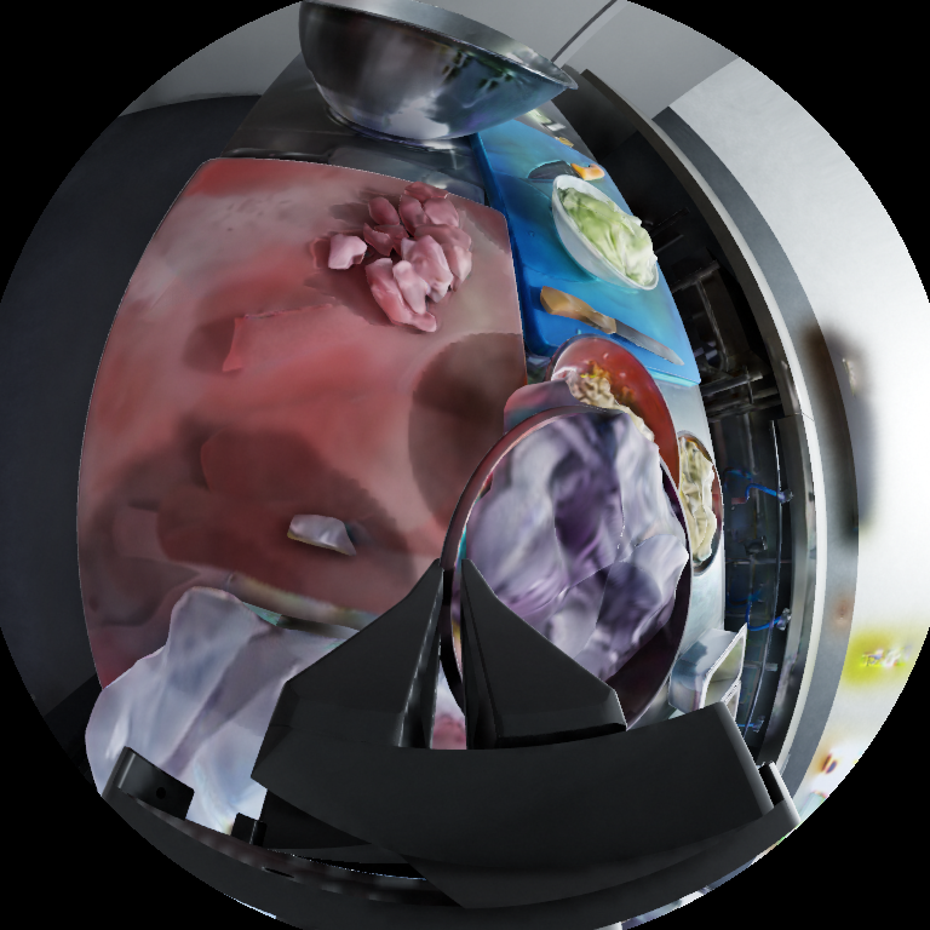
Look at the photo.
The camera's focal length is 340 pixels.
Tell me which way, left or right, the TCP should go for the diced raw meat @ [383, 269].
left
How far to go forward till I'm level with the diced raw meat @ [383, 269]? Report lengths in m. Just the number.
0.146
